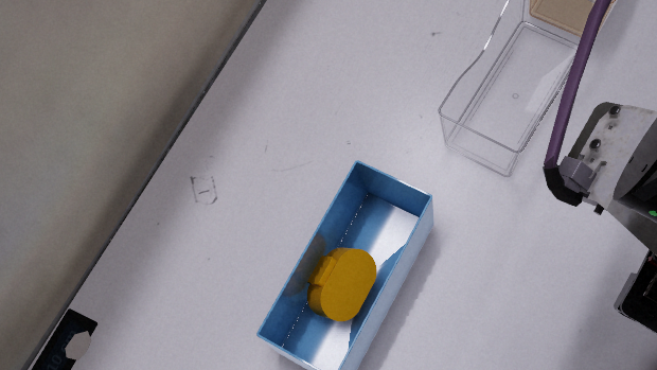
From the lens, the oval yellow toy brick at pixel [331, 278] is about 61.5 cm away.
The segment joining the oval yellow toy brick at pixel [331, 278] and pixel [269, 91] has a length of 22.0 cm.
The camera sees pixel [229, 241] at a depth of 69.3 cm.
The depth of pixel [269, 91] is 74.2 cm.
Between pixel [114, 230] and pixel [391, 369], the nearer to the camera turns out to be pixel [391, 369].
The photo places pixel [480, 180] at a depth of 67.9 cm.
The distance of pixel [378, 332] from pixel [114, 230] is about 28.0 cm.
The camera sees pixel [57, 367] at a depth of 67.4 cm.
